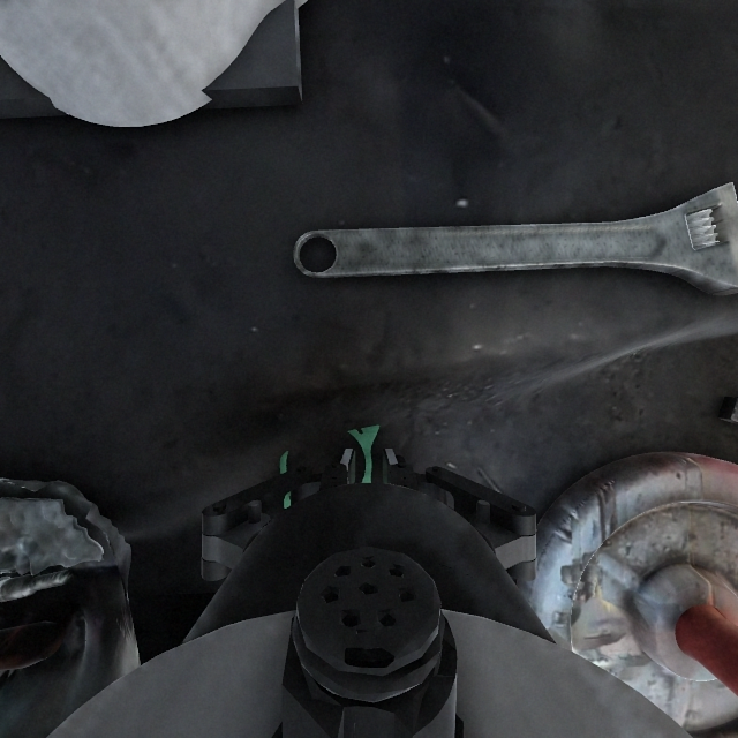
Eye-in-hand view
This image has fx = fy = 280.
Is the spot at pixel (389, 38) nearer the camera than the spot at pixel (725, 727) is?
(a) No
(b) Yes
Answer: b
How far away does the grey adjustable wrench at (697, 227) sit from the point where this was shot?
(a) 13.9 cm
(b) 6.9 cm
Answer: a
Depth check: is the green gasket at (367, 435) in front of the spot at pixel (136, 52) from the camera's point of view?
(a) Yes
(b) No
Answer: b
